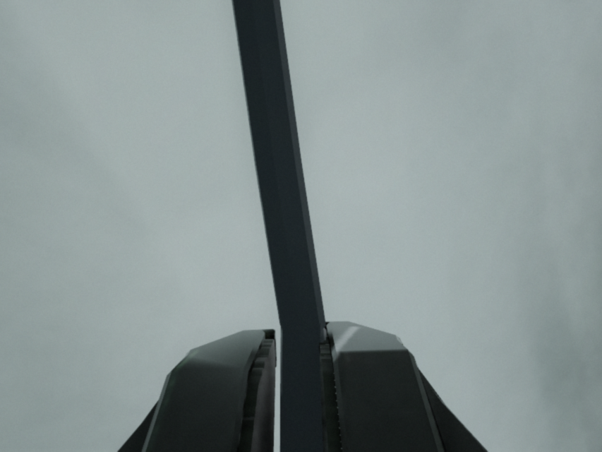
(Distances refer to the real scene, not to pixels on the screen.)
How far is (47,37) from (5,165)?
0.022 m

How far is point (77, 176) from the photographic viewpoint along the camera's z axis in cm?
10.7

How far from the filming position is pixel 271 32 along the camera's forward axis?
2.66 inches

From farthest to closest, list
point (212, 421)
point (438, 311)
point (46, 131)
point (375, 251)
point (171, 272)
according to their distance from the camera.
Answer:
1. point (438, 311)
2. point (375, 251)
3. point (171, 272)
4. point (46, 131)
5. point (212, 421)

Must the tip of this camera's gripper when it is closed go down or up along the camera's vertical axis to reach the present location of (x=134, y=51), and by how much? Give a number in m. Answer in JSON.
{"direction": "up", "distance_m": 0.049}

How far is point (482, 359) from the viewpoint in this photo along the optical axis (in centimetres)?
19.8

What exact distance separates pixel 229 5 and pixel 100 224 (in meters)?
0.049

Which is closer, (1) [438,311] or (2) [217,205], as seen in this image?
(2) [217,205]

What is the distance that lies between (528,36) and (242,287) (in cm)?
11.2

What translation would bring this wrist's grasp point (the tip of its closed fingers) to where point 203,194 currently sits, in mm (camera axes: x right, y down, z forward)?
(-20, -24, 35)

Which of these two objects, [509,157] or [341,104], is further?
[509,157]

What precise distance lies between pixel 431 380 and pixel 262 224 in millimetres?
85

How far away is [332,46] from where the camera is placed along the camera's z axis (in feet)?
0.437

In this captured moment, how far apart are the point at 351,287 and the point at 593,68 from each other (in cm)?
11.7

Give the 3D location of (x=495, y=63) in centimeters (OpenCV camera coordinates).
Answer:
(5.5, -4.5, 16.8)

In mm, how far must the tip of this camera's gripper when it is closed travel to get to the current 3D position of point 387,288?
78

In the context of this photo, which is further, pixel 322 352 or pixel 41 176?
pixel 41 176

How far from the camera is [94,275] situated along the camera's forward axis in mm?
113

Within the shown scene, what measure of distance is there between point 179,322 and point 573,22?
15.0 centimetres

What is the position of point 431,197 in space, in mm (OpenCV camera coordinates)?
(36, -8, 165)

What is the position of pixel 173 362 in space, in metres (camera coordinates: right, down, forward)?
(-0.027, 0.029, 0.127)

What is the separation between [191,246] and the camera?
12.4 centimetres

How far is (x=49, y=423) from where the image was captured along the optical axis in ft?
0.374

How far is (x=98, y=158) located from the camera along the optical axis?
0.108m

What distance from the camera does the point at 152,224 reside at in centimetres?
11.7

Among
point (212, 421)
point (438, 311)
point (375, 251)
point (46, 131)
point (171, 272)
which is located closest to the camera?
point (212, 421)

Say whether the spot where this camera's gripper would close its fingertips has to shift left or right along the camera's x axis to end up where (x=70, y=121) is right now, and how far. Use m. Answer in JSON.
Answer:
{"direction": "left", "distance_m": 0.040}
